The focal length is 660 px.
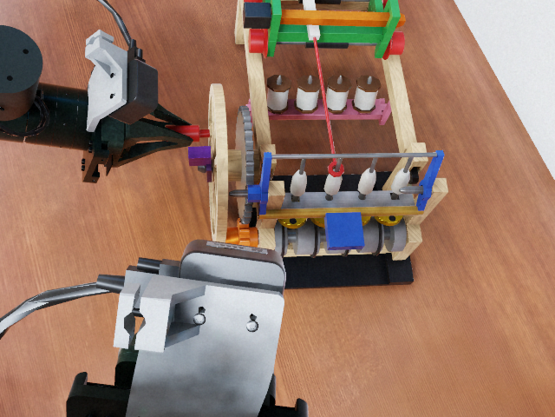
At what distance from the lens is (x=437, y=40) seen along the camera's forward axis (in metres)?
0.84

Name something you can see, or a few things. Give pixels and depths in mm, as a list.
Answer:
- creel (364, 106): 714 mm
- spindle (330, 185): 601 mm
- long white bar (311, 29): 642 mm
- wheel (225, 162): 555 mm

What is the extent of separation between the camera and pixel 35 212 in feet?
2.27

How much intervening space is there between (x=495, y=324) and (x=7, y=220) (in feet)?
1.71

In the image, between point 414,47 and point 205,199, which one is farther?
point 414,47

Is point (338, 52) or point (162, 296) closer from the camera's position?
point (162, 296)

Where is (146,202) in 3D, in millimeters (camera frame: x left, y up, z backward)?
(140, 6, -709)

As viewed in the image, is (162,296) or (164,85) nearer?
(162,296)

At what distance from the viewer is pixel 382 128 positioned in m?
0.78

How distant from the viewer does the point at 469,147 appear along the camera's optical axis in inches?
30.89

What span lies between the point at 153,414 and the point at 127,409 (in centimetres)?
1.0

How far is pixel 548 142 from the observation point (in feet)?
2.54

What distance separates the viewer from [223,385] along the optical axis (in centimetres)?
25.9

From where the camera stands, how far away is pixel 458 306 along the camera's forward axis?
70.7 centimetres

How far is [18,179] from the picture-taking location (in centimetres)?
70.2

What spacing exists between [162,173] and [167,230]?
0.219 ft

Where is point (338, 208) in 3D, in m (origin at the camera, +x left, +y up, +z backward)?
(-0.055, 0.000, -0.600)
